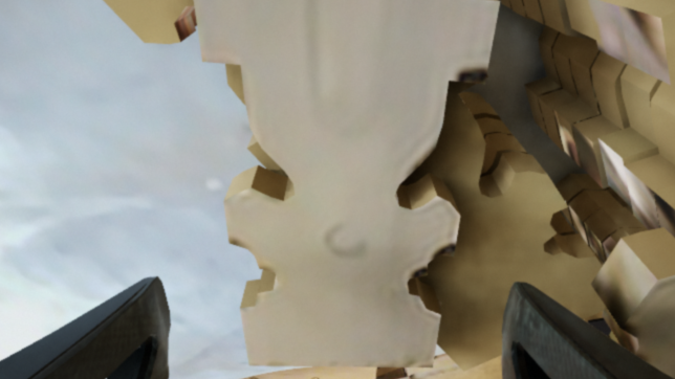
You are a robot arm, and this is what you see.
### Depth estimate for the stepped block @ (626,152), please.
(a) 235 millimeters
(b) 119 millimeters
b

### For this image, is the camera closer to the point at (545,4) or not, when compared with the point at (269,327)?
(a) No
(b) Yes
b

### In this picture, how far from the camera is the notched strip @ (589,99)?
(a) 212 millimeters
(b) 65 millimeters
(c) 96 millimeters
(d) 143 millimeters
d

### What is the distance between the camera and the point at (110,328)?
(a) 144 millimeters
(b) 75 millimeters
b

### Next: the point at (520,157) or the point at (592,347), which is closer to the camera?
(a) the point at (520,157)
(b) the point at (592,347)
b

